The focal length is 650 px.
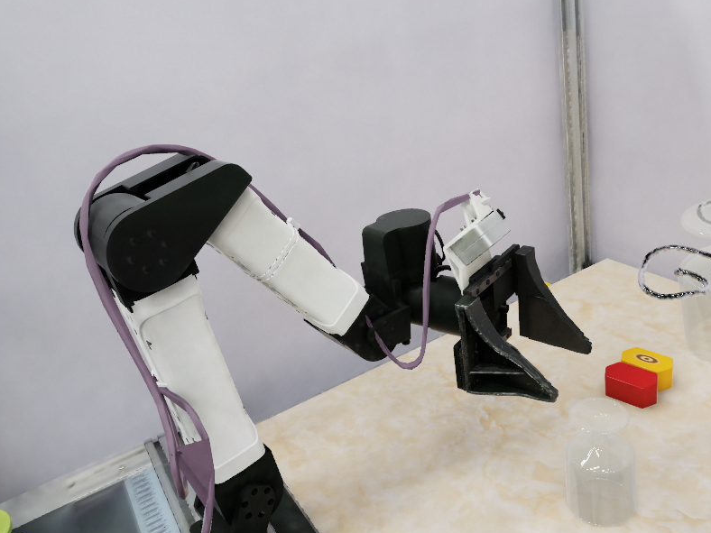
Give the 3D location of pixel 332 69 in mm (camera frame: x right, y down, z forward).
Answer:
(-31, -270, 896)

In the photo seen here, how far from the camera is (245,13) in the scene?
0.822m

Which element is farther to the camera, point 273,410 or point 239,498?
point 273,410

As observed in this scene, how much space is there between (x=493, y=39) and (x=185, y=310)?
71.6cm

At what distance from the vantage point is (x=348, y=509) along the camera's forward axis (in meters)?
0.728

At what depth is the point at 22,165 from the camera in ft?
2.458

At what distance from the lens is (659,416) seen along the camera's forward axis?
769 millimetres

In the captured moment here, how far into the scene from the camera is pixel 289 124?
34.93 inches

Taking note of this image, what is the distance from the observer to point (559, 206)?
1174 mm

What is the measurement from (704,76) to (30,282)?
0.922m

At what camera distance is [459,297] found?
638 mm

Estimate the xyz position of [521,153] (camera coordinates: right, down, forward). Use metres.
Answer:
(0.280, -0.191, 1.097)

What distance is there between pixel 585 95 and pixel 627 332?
401 millimetres

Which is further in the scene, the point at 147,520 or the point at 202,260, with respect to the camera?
the point at 202,260

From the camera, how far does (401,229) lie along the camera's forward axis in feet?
2.110

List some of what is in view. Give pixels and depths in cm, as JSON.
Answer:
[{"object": "clear wine glass", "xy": [611, 465], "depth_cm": 61.6}, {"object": "yellow toy block", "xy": [656, 362], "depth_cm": 81.0}, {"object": "silver wine glass rack", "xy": [684, 272], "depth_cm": 39.9}]

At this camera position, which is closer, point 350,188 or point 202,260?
point 202,260

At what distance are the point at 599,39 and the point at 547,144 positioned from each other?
18.5 centimetres
